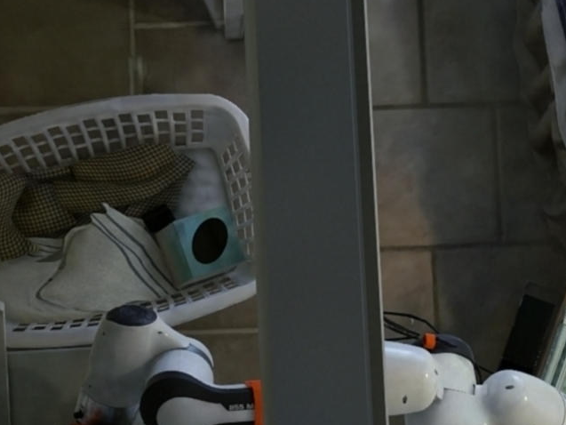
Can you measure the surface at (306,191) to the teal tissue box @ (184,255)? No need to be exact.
roughly 5 feet
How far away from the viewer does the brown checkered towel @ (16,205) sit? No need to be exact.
roughly 12 feet
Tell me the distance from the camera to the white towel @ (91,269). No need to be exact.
roughly 11 feet
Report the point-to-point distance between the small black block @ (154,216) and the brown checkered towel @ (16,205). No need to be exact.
roughly 1 foot
